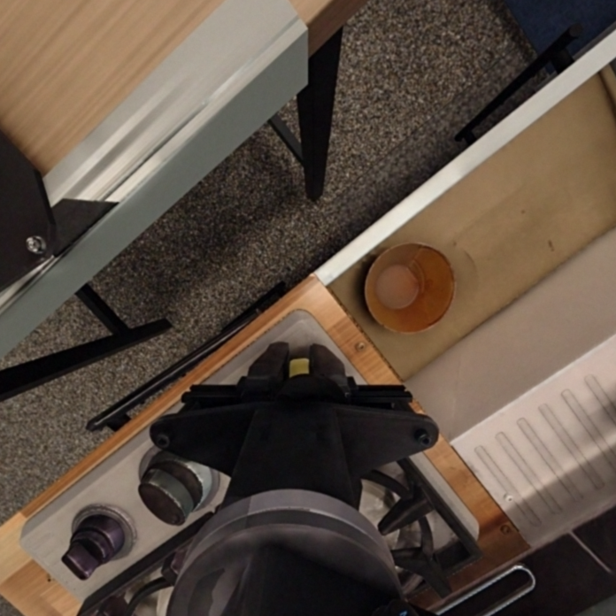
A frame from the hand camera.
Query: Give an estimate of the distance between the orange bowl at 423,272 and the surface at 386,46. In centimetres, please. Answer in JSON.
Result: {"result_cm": 73.0}
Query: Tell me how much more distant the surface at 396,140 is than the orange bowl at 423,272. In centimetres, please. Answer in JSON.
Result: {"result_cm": 37.9}
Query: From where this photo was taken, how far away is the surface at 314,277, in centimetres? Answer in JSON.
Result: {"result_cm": 15.8}
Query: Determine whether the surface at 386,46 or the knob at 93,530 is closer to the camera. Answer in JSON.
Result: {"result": "knob at 93,530"}
